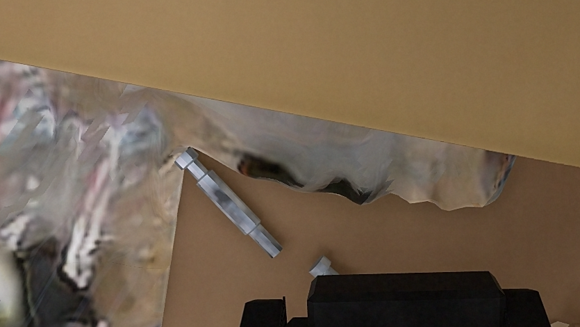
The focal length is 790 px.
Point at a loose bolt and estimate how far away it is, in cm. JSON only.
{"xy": [242, 220], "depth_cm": 21.8}
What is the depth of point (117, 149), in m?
0.213
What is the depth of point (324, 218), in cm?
22.5
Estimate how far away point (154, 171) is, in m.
0.219
